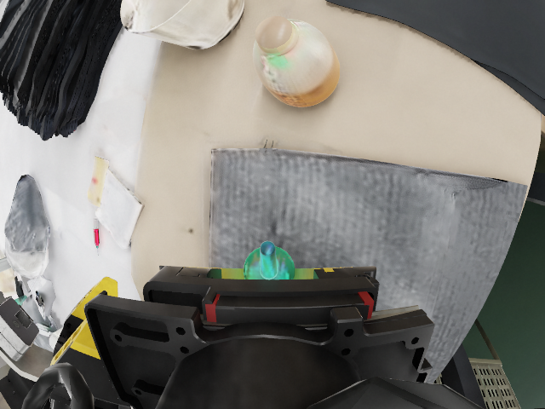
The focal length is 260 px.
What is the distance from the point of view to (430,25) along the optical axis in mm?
161

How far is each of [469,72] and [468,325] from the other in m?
0.250

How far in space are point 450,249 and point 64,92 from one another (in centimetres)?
50.7

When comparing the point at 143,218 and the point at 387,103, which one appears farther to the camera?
the point at 143,218

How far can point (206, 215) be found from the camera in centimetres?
27.3

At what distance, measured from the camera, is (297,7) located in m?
0.201

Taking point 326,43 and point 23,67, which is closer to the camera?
point 326,43

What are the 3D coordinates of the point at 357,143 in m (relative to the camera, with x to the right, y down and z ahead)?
(0.074, -0.053, 0.211)

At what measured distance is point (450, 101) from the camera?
175 mm

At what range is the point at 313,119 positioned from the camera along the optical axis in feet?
0.719

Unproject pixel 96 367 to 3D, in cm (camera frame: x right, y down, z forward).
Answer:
(-10.7, 9.9, 10.7)

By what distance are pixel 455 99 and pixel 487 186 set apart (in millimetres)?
83

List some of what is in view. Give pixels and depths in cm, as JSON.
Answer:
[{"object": "grey plastic bag", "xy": [24, 232], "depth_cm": 36.9}, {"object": "white packet", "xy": [116, 200], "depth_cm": 31.4}, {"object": "small squat bottle", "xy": [313, 69], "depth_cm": 15.6}]

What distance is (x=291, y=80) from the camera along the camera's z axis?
0.529ft

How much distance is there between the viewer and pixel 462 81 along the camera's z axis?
0.166 metres

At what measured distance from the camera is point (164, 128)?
0.273 meters

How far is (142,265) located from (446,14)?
47.1 cm

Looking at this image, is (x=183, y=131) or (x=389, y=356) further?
(x=183, y=131)
